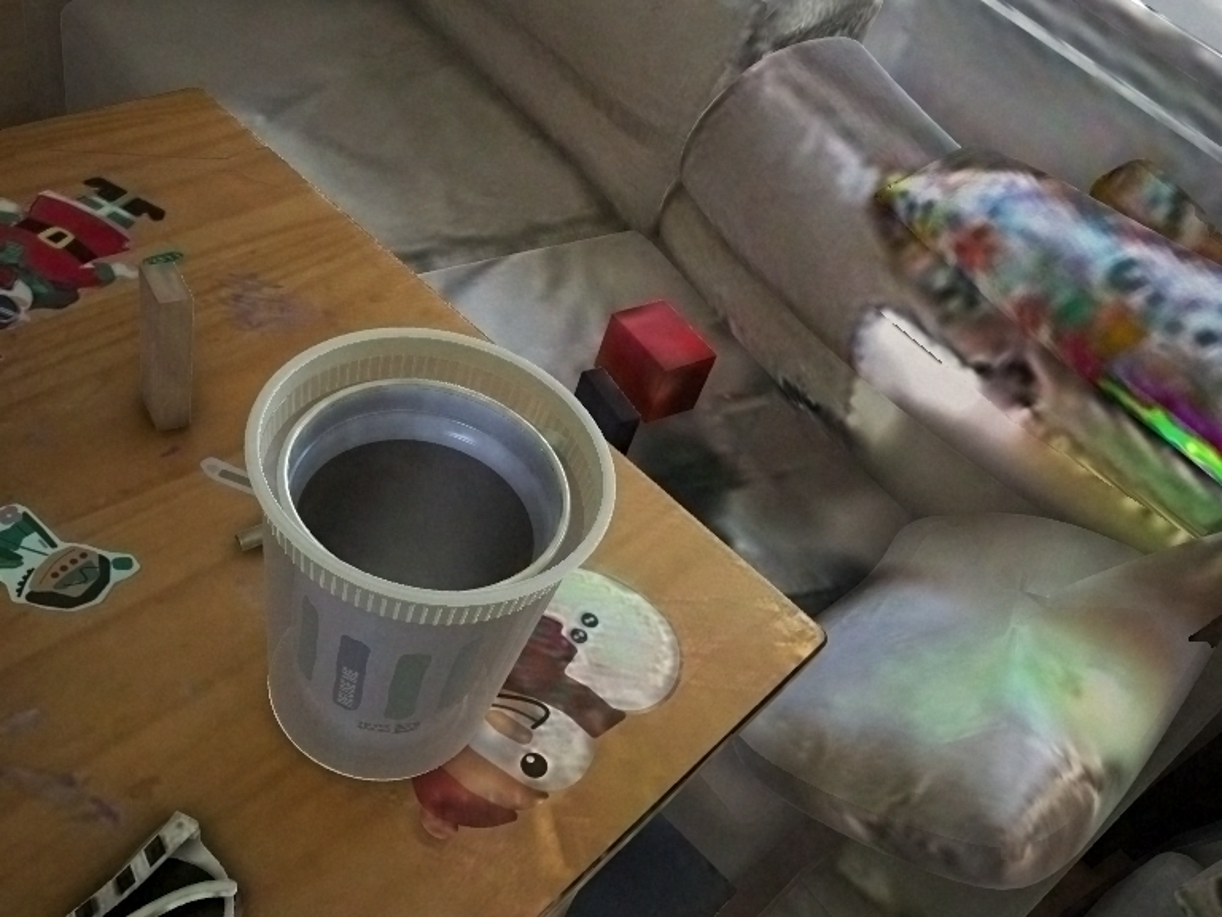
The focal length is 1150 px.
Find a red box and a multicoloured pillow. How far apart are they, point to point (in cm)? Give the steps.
Red box: at (661, 370), depth ≈ 143.6 cm
Multicoloured pillow: at (1085, 308), depth ≈ 135.5 cm
Gap in the image plane ≈ 50.3 cm
Depth gap = 143.6 − 135.5 = 8.1 cm
Straight-line distance = √(gap in the image plane² + depth gap²) = √(50.3² + 8.1²) = 50.9 cm
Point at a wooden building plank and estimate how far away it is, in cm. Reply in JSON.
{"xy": [158, 295], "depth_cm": 46.6}
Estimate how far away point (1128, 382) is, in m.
1.316
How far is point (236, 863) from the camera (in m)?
0.397
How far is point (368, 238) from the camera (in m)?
0.652
